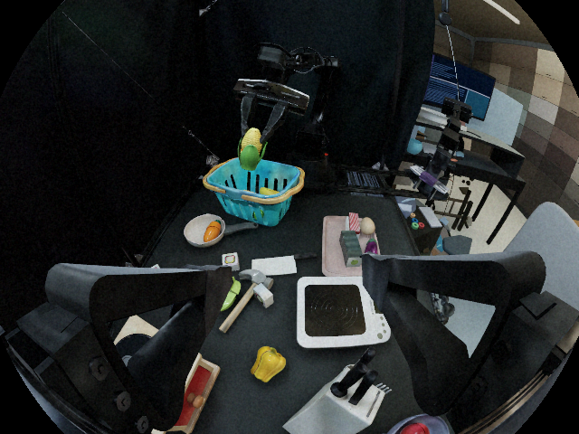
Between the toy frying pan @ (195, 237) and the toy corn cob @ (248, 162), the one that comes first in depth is the toy corn cob.
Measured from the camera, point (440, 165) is 15.0 inches away.
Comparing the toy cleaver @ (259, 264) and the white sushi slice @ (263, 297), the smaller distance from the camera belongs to the white sushi slice.
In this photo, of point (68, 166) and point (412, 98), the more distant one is point (412, 98).
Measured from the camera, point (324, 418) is 7.2 inches away.
